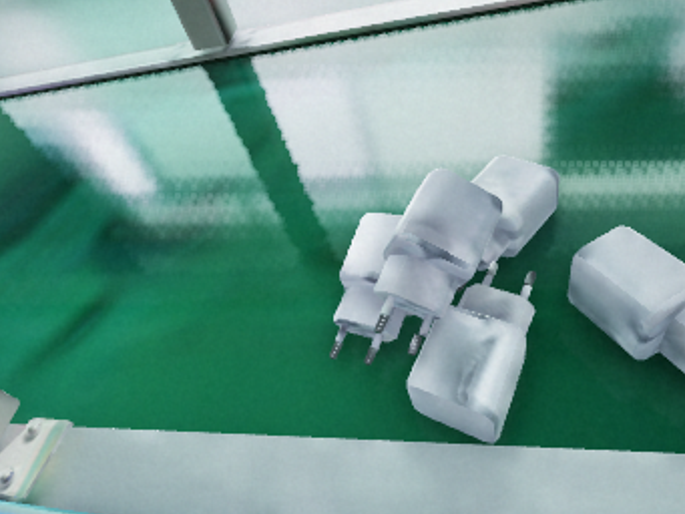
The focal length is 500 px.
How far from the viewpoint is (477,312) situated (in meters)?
0.221

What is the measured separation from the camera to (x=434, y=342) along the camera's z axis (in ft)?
0.678

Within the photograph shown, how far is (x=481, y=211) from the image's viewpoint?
223 millimetres

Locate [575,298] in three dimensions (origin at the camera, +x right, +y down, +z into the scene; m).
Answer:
(0.109, 0.020, 0.225)

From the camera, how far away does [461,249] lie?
21.3 centimetres

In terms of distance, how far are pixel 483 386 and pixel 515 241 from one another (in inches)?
3.58

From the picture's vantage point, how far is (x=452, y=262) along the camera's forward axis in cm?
21.1

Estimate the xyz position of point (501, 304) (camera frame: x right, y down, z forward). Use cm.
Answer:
(7.3, 2.3, 22.1)

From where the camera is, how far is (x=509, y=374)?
19.3 centimetres

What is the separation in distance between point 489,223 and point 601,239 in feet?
0.155

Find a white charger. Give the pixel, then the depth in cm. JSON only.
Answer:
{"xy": [461, 221], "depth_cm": 21.8}

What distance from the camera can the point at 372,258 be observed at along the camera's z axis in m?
0.247

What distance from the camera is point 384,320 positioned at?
208mm
